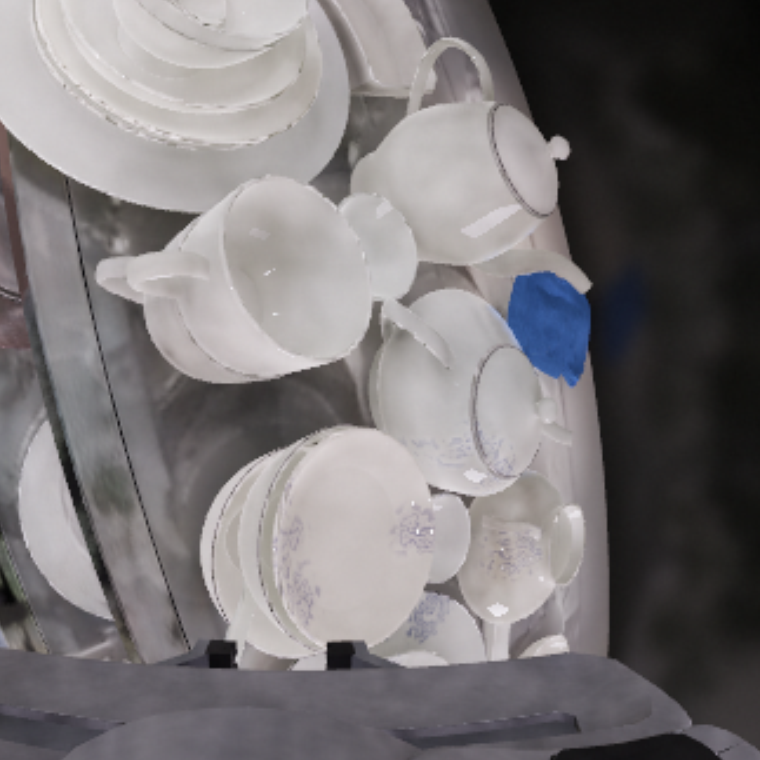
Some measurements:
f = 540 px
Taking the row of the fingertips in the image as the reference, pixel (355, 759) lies below it.
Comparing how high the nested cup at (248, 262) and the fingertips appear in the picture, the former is higher.
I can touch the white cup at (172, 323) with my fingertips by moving 0.05 m to the left, 0.14 m up and 0.04 m forward.
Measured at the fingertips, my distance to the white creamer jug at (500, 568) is 0.27 m.
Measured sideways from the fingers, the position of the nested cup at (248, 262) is 0.02 m to the left.
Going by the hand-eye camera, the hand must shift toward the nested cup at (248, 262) up.
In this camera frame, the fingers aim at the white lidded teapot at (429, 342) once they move up.
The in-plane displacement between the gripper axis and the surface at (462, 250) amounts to 0.12 m to the right and 0.21 m up.
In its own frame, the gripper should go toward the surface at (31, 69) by 0.14 m to the left and 0.29 m up.
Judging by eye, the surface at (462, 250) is 0.34 m from the camera.
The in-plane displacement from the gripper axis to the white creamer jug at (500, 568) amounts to 0.17 m to the right and 0.02 m down.
